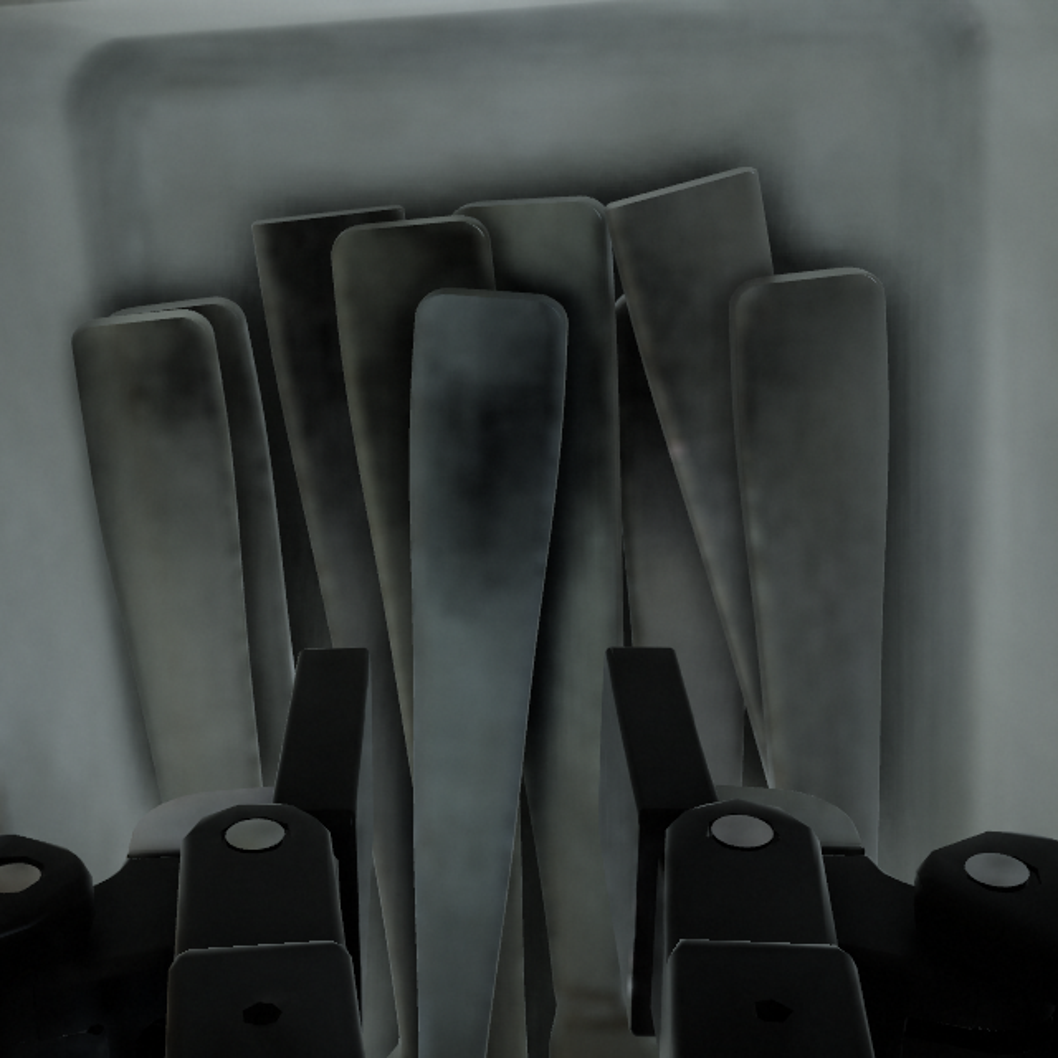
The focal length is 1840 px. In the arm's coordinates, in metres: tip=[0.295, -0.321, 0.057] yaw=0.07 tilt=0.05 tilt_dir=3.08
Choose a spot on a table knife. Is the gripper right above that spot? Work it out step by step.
Table knife: pixel (789, 442)
Spot straight below the gripper: (493, 614)
Offset right in the picture ≈ 0.034 m
Offset up in the picture ≈ 0.022 m
Picture right, in the arm's axes = (cos(yaw), sin(yaw)) = (cos(0.07), sin(0.07)) = (0.998, 0.070)
Picture up, in the arm's axes = (-sin(yaw), cos(yaw)) = (-0.070, 0.998)
Move = offset right × picture right + offset up × picture up = 0.034 × (0.998, 0.070) + 0.022 × (-0.070, 0.998) = (0.032, 0.024) m
Target = tip + move = (0.295, -0.321) + (0.032, 0.024) = (0.327, -0.297) m
Distance to move = √(0.032² + 0.024²) = 0.040 m
Lined up (within 0.02 m)? 0.040 ≥ 0.02, so no
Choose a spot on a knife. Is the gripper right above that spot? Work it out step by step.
Knife: pixel (475, 762)
Spot straight below the gripper: (493, 614)
Offset right in the picture ≈ -0.002 m
Offset up in the picture ≈ -0.020 m
Picture right, in the arm's axes = (cos(yaw), sin(yaw)) = (cos(0.07), sin(0.07)) = (0.998, 0.070)
Picture up, in the arm's axes = (-sin(yaw), cos(yaw)) = (-0.070, 0.998)
Move = offset right × picture right + offset up × picture up = -0.002 × (0.998, 0.070) + (-0.020) × (-0.070, 0.998) = (-0.001, -0.020) m
Target = tip + move = (0.295, -0.321) + (-0.001, -0.020) = (0.294, -0.341) m
Distance to move = √((-0.001)² + (-0.020)²) = 0.02002 m
Lined up (within 0.02 m)? 0.02002 ≥ 0.02, so no
